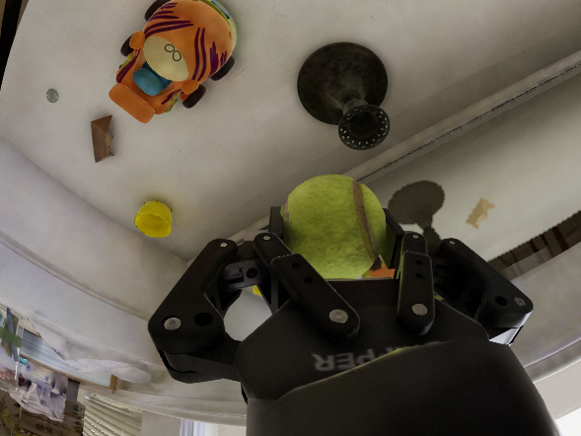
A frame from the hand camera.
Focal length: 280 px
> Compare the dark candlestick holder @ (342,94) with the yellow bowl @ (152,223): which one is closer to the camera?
The dark candlestick holder.
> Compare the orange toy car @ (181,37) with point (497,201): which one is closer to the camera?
The orange toy car @ (181,37).
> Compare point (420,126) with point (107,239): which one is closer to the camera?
Point (420,126).
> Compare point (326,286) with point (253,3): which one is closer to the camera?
Point (326,286).
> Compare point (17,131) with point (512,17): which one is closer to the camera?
Point (512,17).
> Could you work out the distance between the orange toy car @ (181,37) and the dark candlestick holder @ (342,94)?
Approximately 0.145 meters.
